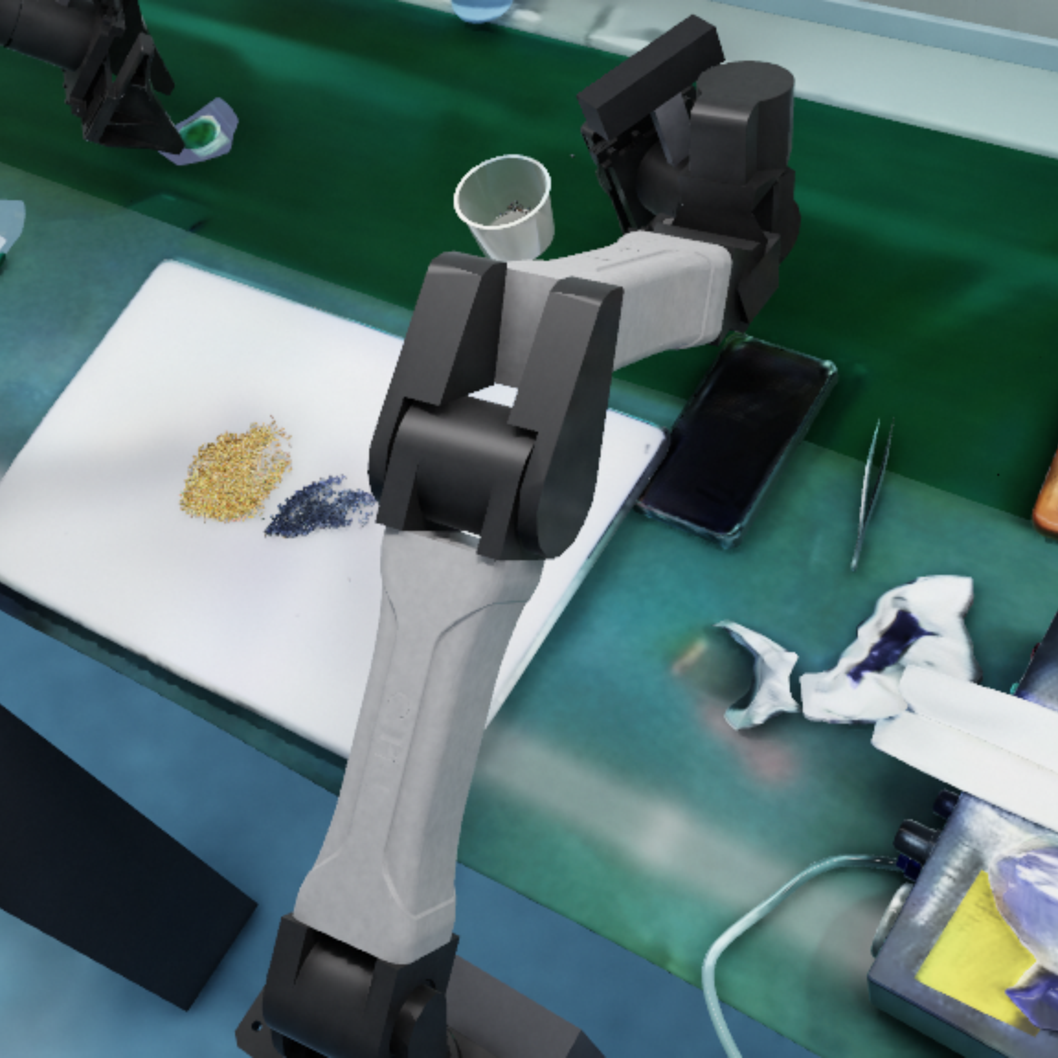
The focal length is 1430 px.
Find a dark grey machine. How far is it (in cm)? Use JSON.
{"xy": [930, 932], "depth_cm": 70.5}
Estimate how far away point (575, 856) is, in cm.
82.5
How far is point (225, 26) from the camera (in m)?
1.315
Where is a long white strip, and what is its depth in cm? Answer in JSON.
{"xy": [935, 730], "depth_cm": 75.5}
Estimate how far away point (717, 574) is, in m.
0.898
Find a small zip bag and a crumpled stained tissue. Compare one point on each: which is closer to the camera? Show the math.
Small zip bag: pixel (217, 116), depth ≈ 124.5 cm
Crumpled stained tissue: pixel (866, 687), depth ≈ 82.6 cm
Comparison: 82.6 < 124.5
Closer to the camera: crumpled stained tissue
